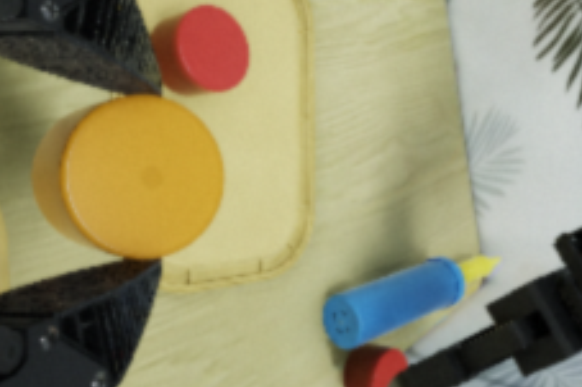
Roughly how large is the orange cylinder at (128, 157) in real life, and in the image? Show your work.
Physical span ≈ 5.2 cm
Opposite edges: (128, 94), (128, 258)
Span in the image = 258 - 94 = 164 px
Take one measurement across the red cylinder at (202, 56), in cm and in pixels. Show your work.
Physical span ≈ 5.2 cm
Opposite edges: (189, 8), (213, 92)
Span in the image = sqrt((213 - 189)^2 + (92 - 8)^2) = 87 px
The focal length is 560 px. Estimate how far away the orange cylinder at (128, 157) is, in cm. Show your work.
Depth = focal length * physical span / span in the image = 560 * 5.2 / 164 = 17.8 cm
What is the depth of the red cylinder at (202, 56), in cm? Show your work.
Depth = focal length * physical span / span in the image = 560 * 5.2 / 87 = 33.5 cm
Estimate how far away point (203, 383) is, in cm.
40.1
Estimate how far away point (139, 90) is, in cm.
18.0
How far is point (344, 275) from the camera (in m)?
0.514
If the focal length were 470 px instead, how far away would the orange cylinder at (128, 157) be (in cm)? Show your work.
Depth = focal length * physical span / span in the image = 470 * 5.2 / 164 = 14.9 cm
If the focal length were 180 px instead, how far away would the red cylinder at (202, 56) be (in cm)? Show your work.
Depth = focal length * physical span / span in the image = 180 * 5.2 / 87 = 10.8 cm
